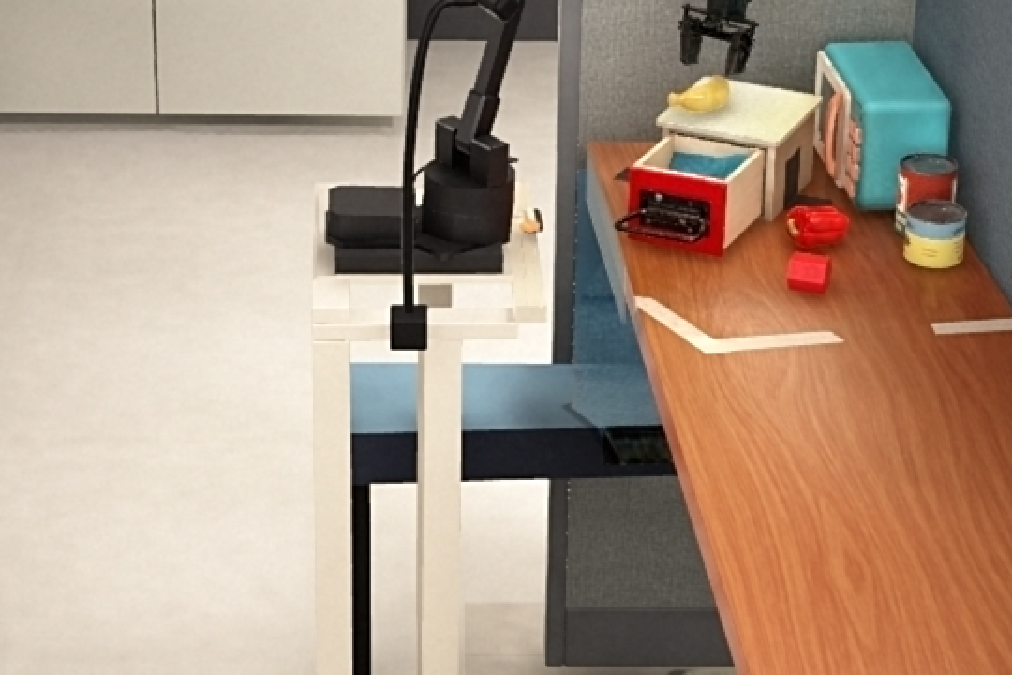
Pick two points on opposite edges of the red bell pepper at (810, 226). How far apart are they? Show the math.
True span ≈ 7.1 cm
Endpoints: (785, 226), (846, 226)
Span in the image = 846 - 785 = 61 px
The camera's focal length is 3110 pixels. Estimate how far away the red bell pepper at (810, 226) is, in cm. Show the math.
Distance = focal length × true span / span in the image = 3110 × 7.1 / 61 = 362.0 cm
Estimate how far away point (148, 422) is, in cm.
467.7
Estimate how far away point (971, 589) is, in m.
2.816
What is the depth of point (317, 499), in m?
3.398
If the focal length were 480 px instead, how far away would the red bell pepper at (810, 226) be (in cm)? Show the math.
Distance = focal length × true span / span in the image = 480 × 7.1 / 61 = 55.9 cm
